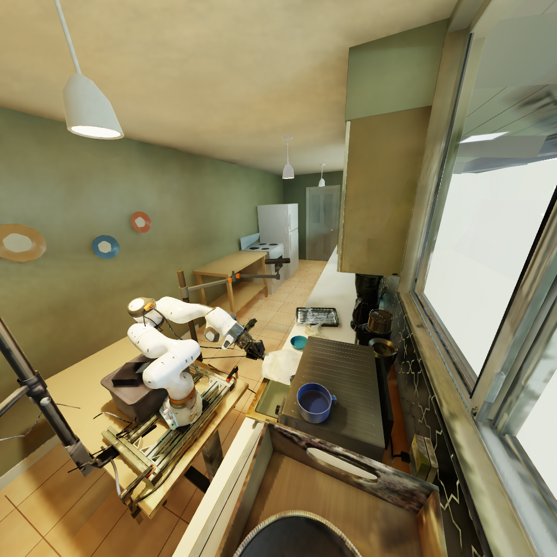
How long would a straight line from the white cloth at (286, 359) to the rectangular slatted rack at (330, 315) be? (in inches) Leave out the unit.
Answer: 30.8
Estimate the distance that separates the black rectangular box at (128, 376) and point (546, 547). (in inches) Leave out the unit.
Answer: 54.2
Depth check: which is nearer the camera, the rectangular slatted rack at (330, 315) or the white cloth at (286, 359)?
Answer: white cloth
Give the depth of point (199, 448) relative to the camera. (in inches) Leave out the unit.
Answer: 36.4
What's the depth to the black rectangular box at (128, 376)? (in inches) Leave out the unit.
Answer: 39.8
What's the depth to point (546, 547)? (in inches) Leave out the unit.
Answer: 13.1
